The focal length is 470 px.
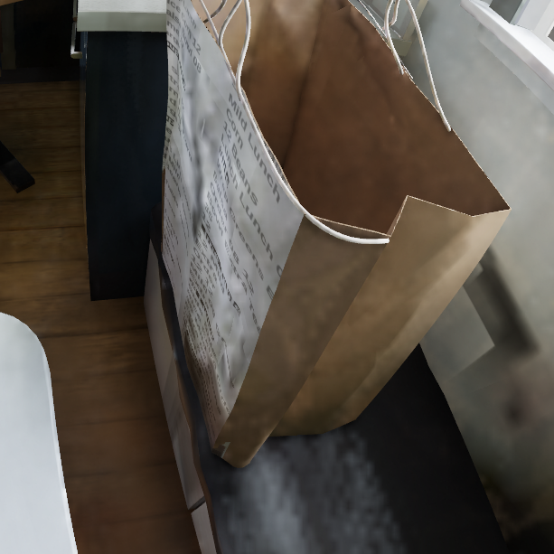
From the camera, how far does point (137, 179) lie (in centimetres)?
97.9

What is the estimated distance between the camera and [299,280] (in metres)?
0.40

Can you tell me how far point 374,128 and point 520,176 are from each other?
29.6 cm

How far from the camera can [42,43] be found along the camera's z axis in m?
1.60

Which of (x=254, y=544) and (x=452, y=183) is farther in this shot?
(x=254, y=544)

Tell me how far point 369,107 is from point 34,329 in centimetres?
110.2

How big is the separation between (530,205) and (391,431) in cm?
47.6

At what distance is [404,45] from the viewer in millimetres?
865

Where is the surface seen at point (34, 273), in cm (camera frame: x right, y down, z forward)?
(-74.6, 0.2, 131.4)

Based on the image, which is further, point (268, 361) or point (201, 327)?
point (201, 327)

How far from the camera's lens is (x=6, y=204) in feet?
4.64

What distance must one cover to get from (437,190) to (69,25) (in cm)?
173.8

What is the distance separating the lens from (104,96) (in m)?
0.77

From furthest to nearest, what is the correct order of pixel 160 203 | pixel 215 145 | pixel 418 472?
1. pixel 160 203
2. pixel 418 472
3. pixel 215 145

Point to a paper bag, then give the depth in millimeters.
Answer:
(314, 165), 748 millimeters

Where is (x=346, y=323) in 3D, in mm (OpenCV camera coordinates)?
(78, 53, 523)

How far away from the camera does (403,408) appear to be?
884mm

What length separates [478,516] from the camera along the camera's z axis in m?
0.78
